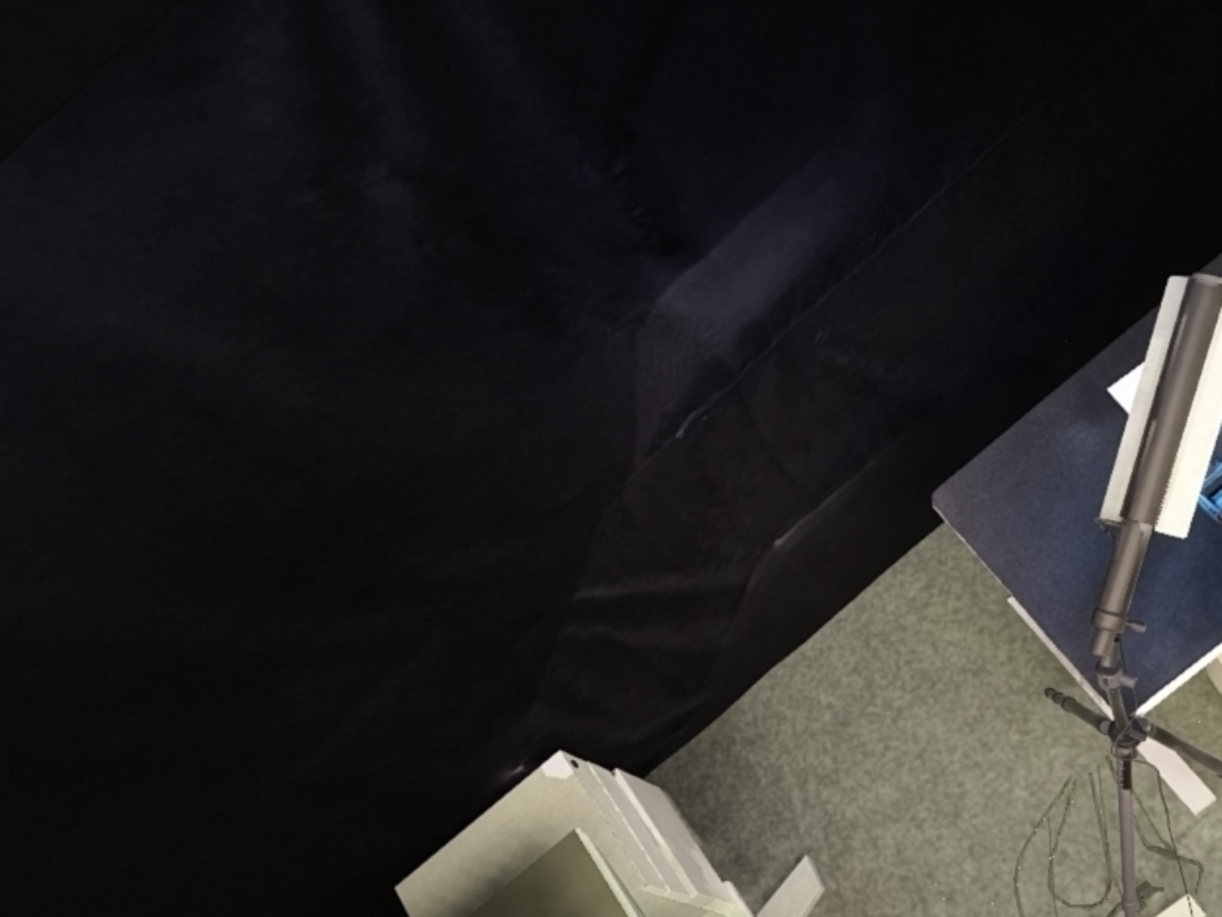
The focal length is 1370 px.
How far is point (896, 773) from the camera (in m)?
3.487
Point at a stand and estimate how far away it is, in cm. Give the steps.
Location: (1202, 350)
Edges: (1106, 492), (1192, 518)
Apparent size = sqrt((1192 - 1106)^2 + (518 - 492)^2) = 90 px
Physical size ≈ 13.0 cm
Depth = focal length * physical size / apparent size = 1370 * 13.0 / 90 = 197.9 cm
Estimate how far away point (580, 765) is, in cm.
325.5
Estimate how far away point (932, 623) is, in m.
3.578
